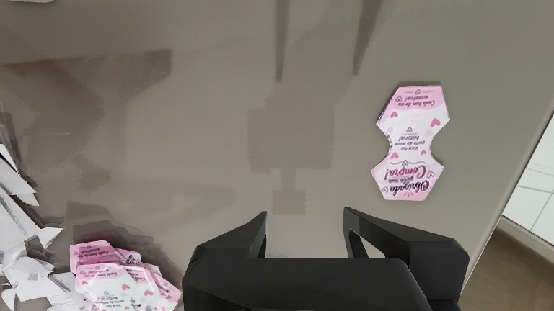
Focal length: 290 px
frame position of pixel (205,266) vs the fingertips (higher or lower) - Lower.
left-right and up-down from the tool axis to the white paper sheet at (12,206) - Shift 213 millimeters left and 15 millimeters down.
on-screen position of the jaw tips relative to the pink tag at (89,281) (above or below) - Above.
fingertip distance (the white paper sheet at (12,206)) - 218 millimeters.
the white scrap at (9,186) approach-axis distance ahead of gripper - 42 millimeters.
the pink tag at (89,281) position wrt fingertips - Left by 164 millimeters, down by 77 millimeters and forward by 31 millimeters.
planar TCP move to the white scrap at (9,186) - Left by 212 millimeters and up by 1 millimeter.
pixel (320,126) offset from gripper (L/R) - Right by 13 millimeters.
